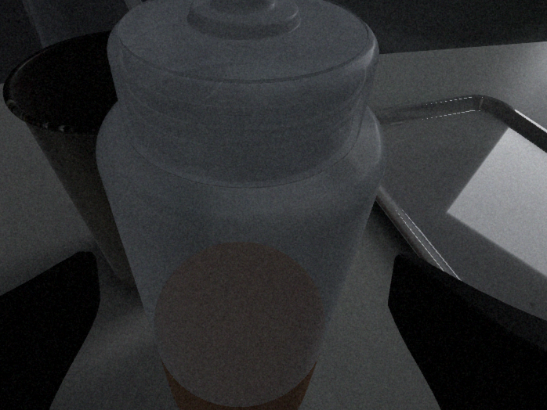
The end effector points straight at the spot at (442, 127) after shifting 182 mm right and 8 mm up.
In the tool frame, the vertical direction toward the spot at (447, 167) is down.
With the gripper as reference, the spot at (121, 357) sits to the left.
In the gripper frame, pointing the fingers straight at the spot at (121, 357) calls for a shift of 62 mm left and 74 mm down.
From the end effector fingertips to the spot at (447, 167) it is 235 mm.
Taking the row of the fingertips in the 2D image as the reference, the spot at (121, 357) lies below it.
